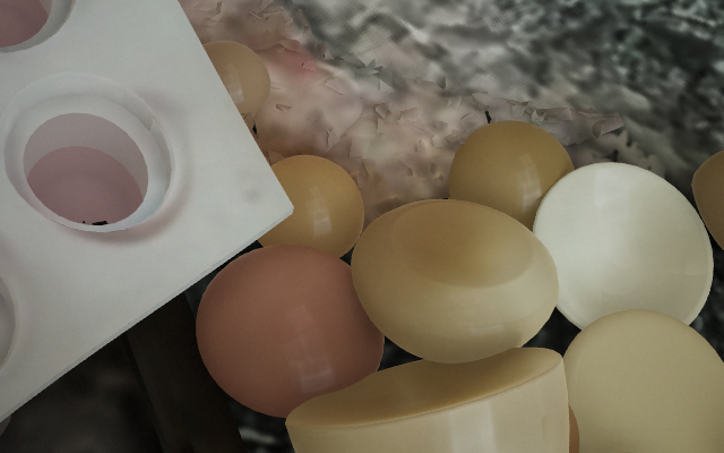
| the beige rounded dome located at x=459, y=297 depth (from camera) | 36.5 cm |
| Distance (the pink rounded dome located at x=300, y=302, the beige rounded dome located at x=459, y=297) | 3.7 cm |
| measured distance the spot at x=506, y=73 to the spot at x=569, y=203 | 4.7 cm |
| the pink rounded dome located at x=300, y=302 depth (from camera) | 37.2 cm |
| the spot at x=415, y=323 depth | 36.6 cm |
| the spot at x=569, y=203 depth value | 40.7 cm |
